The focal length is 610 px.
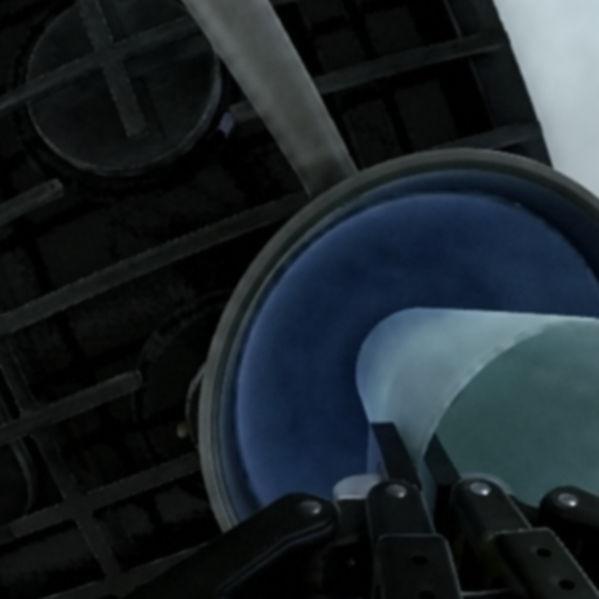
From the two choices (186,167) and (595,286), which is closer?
(595,286)

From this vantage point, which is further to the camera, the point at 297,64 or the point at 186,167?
the point at 186,167

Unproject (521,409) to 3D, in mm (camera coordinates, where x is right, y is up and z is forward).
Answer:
(89, -42, 232)

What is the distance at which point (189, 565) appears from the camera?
0.306ft

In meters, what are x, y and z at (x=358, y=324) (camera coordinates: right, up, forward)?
(0.028, -0.012, 0.290)

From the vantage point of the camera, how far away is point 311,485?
0.280 meters

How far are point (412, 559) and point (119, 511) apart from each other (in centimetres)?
31.3

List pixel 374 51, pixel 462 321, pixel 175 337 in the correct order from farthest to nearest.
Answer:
pixel 175 337 > pixel 374 51 > pixel 462 321

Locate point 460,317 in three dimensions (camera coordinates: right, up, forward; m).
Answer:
(0.052, -0.005, 0.192)

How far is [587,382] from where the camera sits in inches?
7.50

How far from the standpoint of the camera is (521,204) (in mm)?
235

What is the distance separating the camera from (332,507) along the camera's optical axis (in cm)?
11.3

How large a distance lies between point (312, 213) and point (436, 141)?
0.542 feet

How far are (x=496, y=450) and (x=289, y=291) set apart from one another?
110mm

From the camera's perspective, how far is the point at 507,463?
0.733ft

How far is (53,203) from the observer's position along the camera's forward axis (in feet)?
1.092

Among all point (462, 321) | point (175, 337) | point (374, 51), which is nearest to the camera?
point (462, 321)

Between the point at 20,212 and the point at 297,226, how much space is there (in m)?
0.155

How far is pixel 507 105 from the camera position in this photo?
0.302 m

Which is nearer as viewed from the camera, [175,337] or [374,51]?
[374,51]

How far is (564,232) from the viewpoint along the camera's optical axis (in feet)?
0.775

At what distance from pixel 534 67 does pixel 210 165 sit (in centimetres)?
20.0

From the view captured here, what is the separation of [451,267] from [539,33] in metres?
0.170
